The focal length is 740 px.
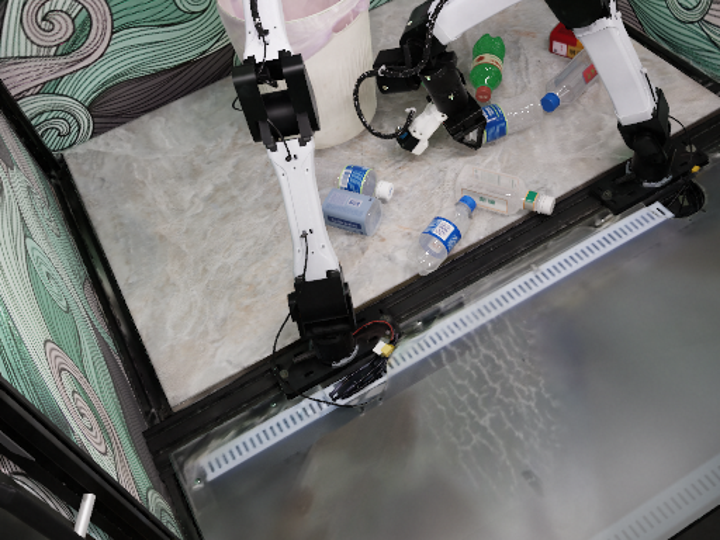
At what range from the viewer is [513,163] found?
132.8 cm

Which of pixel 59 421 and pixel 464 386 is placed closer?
pixel 59 421

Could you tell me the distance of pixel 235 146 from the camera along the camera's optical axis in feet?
4.828

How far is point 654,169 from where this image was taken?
120.5 centimetres

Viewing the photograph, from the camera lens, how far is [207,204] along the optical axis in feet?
4.545

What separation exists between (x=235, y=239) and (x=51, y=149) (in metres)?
0.528

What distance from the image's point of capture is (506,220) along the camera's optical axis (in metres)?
1.252

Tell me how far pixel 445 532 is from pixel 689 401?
37.8cm

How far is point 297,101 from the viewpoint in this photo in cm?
95.5

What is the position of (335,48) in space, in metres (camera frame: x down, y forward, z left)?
(-0.374, 1.252, 0.042)

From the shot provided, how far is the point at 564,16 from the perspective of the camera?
40.00 inches

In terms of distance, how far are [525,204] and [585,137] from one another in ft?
0.723

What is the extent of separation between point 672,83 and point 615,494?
0.816 metres

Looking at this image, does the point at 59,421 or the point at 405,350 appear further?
the point at 405,350

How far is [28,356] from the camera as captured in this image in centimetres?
75.0

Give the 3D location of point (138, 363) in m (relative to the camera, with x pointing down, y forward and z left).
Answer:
(0.159, 1.260, 0.376)

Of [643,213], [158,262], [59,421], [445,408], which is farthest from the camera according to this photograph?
[158,262]
